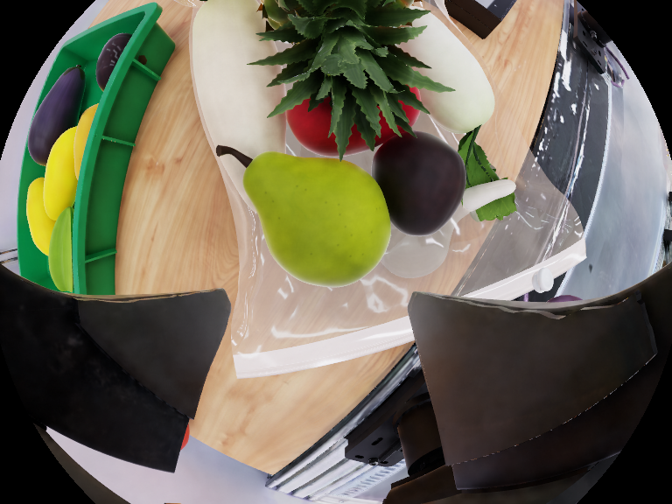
Q: Depth estimate for the green pear at 331,207, please. (Unit: millimetres)
A: 99 mm
Q: Tell me which of the surface at 348,27 and the surface at 229,82 sits nearer to the lens.
A: the surface at 348,27
Q: Please tell me the depth of the food at 369,63 as seen from the camera. (Unit: millimetres)
A: 65 mm
Q: I'm checking: the surface at 132,328 further than 20 mm from the camera? Return a boolean.
A: true
Q: For the surface at 276,255 and the surface at 382,93, which is farther from the camera?
A: the surface at 276,255
Q: What's the camera's distance to the surface at 156,319 (millimetres)?
A: 50 mm
Q: how far away is the surface at 213,353 from the camera in this shot
(Unit: millimetres)
A: 81 mm
